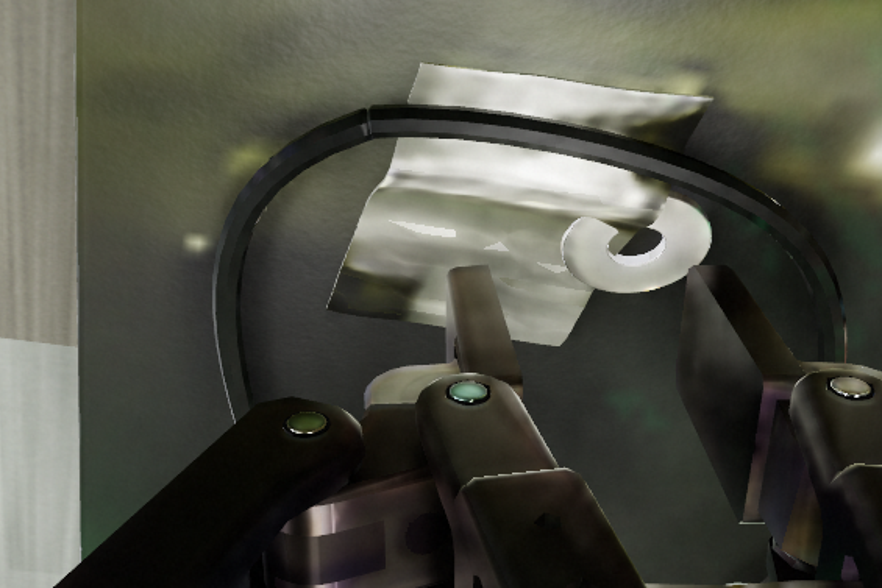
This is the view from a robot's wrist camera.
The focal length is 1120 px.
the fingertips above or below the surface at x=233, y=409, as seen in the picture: above
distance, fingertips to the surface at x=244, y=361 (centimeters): 5.6
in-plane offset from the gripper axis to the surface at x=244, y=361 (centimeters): left: 5.4, then down: 1.2
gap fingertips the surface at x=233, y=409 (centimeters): 6.3
